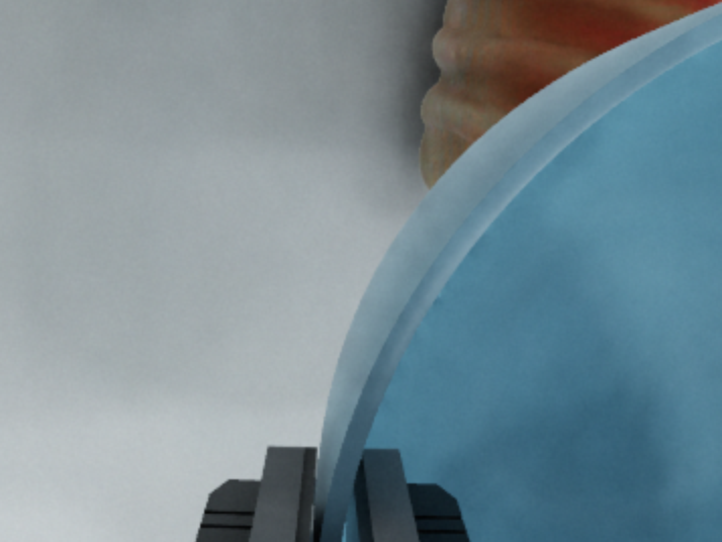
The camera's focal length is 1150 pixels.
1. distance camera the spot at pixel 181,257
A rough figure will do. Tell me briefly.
The spot at pixel 181,257 lies at roughly 11 inches from the camera.
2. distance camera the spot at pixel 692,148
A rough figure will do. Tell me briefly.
The spot at pixel 692,148 lies at roughly 8 inches from the camera.
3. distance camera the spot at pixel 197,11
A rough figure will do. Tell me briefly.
The spot at pixel 197,11 lies at roughly 10 inches from the camera.
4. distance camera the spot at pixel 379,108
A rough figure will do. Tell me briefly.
The spot at pixel 379,108 lies at roughly 11 inches from the camera.
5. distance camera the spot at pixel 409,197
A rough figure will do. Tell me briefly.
The spot at pixel 409,197 lies at roughly 11 inches from the camera.
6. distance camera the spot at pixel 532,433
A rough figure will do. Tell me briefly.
The spot at pixel 532,433 lies at roughly 9 inches from the camera.
